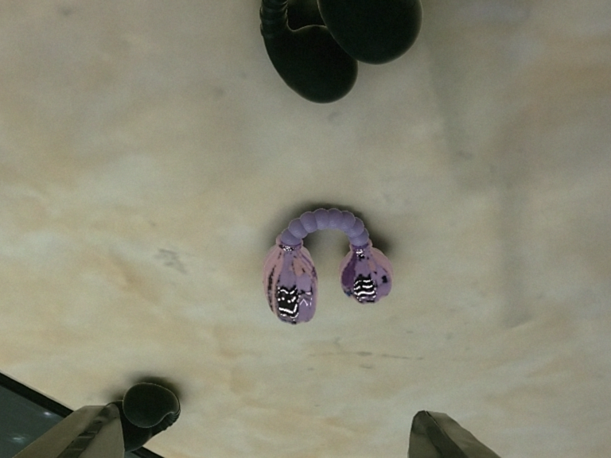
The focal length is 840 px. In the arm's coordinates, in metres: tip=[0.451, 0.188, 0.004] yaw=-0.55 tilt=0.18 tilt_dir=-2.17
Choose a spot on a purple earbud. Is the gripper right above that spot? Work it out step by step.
Purple earbud: pixel (298, 278)
Where the gripper would land: (265, 158)
Error right in the image ≈ 0.007 m
Error up in the image ≈ -0.023 m
Image right, in the arm's axes = (cos(yaw), sin(yaw)) = (cos(-0.55), sin(-0.55)) = (0.853, -0.523)
Image up, in the arm's axes = (-sin(yaw), cos(yaw)) = (0.523, 0.853)
Move = error right * image right + error up * image up = 0.007 * (0.853, -0.523) + (-0.023) * (0.523, 0.853) = (-0.006, -0.023) m
Goal = tip + move = (0.451, 0.188) + (-0.006, -0.023) = (0.445, 0.165) m
Distance to move = sqrt((-0.006)^2 + (-0.023)^2) = 0.024 m
Lined up (within 0.02 m)? 0.024 >= 0.02, so no
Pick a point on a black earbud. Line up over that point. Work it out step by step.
Black earbud: pixel (383, 28)
Where the gripper would land: (265, 158)
Error right in the image ≈ 0.018 m
Error up in the image ≈ 0.047 m
Image right, in the arm's axes = (cos(yaw), sin(yaw)) = (cos(-0.55), sin(-0.55)) = (0.853, -0.523)
Image up, in the arm's axes = (-sin(yaw), cos(yaw)) = (0.523, 0.853)
Move = error right * image right + error up * image up = 0.018 * (0.853, -0.523) + 0.047 * (0.523, 0.853) = (0.040, 0.031) m
Goal = tip + move = (0.451, 0.188) + (0.040, 0.031) = (0.491, 0.219) m
Distance to move = sqrt(0.040^2 + 0.031^2) = 0.051 m
Lined up before the move (within 0.02 m)? 0.051 >= 0.02, so no
